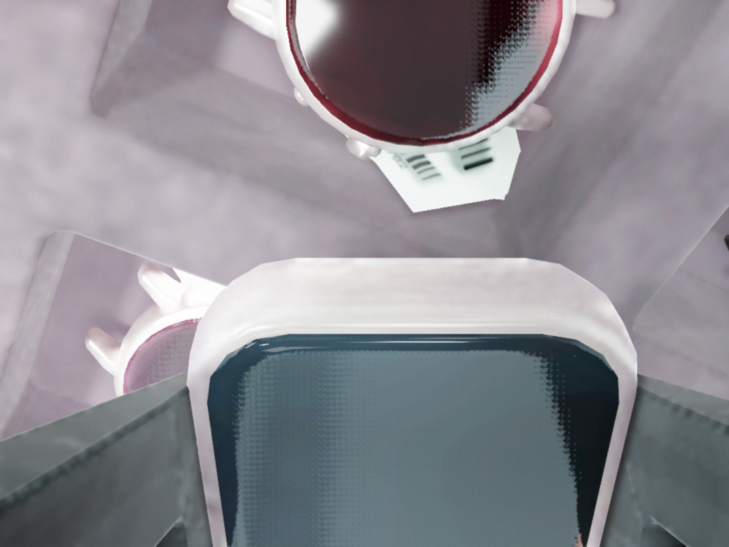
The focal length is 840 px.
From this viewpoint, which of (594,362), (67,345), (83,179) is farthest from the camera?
(67,345)

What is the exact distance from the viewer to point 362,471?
0.071 m

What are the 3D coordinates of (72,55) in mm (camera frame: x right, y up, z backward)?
(-33, 25, -95)

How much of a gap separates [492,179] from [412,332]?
0.074 meters

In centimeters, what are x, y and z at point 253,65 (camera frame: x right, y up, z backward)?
(-1.7, 3.1, -12.7)

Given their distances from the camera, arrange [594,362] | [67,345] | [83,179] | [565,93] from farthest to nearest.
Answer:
[67,345] → [565,93] → [83,179] → [594,362]

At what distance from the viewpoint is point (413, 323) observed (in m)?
0.063

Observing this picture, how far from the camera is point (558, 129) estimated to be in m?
0.122

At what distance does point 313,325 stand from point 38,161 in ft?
0.184

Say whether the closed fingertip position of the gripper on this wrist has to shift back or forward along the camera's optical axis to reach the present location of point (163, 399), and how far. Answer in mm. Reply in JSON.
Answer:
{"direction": "back", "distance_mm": 19}

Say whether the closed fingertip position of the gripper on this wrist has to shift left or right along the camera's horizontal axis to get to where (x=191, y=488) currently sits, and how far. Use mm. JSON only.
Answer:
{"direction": "left", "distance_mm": 18}

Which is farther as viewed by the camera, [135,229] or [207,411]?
[135,229]

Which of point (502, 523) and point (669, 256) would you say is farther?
point (669, 256)

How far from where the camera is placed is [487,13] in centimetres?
10.9

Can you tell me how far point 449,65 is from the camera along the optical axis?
113 millimetres

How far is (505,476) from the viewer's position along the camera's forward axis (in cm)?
7.1

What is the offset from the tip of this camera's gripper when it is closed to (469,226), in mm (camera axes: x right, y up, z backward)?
(11, 22, -41)

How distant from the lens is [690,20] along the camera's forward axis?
97mm

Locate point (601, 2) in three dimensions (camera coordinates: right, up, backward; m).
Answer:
(0.032, 0.036, -0.112)

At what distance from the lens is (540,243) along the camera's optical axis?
0.113 meters

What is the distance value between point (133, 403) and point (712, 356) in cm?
9.4

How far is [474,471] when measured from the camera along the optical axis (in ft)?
0.233

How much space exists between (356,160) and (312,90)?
1.3cm

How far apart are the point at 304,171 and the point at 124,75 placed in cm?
2.7

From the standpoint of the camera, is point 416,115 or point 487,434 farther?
point 416,115

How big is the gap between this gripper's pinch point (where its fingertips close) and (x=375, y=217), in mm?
38
